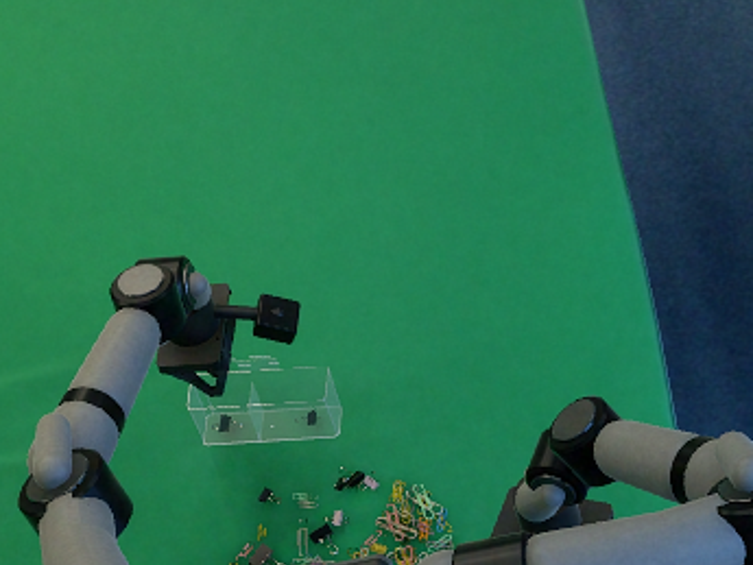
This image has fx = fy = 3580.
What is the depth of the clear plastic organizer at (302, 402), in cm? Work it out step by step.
Actual span ≈ 15.5 cm
Edges: (187, 403), (336, 394)
Span in the image = √((336 - 187)² + (403 - 394)²) = 149 px
Distance = focal length · actual span / span in the image = 3580 · 15.5 / 149 = 372.4 cm
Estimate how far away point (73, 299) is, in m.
3.88
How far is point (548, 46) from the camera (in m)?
3.95
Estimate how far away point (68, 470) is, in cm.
319.5
